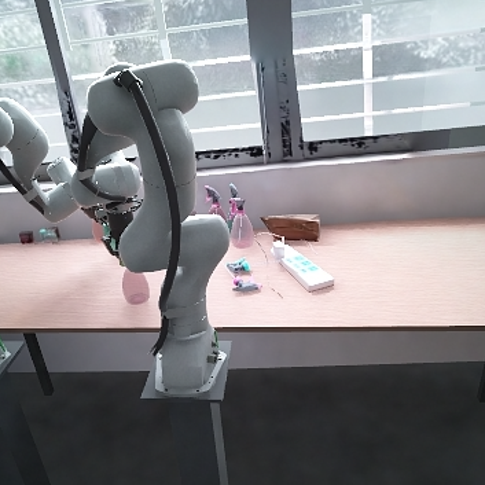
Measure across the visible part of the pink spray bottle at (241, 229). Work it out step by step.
Real size: about 12.5 cm
Edge pixels: (241, 214), (241, 248)
Apparent size = 248 - 214 = 34 px
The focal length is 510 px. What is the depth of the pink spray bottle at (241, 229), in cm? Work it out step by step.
Depth = focal length * real size / apparent size = 510 * 12.5 / 34 = 187.5 cm
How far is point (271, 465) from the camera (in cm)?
196.5
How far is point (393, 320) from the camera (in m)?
1.424
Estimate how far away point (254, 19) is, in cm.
173.6
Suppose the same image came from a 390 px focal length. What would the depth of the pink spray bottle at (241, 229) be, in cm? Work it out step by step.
Depth = focal length * real size / apparent size = 390 * 12.5 / 34 = 143.4 cm
